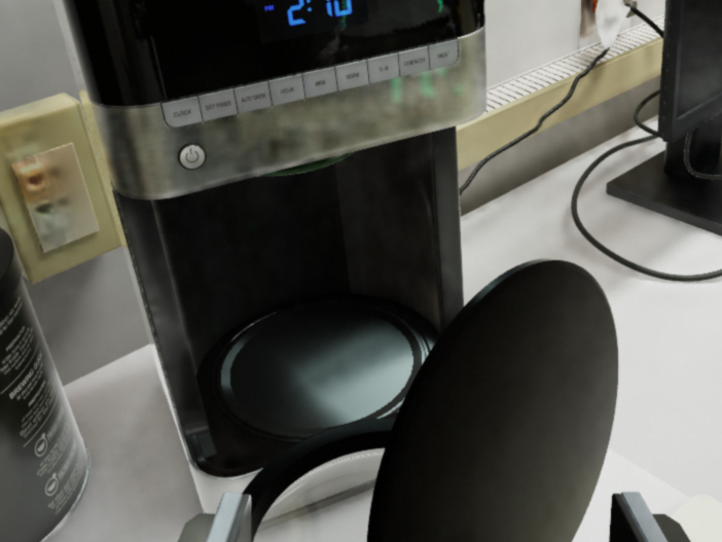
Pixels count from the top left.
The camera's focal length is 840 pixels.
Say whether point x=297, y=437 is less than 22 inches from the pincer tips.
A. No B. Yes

B

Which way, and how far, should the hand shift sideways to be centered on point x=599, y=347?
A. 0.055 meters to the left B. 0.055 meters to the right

B

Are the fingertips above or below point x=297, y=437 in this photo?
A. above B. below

B

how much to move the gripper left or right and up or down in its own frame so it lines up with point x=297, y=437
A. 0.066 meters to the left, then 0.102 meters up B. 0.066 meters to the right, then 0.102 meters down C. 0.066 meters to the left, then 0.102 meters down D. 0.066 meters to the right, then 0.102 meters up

C

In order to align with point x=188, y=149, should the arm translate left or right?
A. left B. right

A

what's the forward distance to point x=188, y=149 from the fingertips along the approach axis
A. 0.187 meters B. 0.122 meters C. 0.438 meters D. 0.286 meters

A

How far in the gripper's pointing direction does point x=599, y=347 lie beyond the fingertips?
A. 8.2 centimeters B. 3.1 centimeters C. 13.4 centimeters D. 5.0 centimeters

D

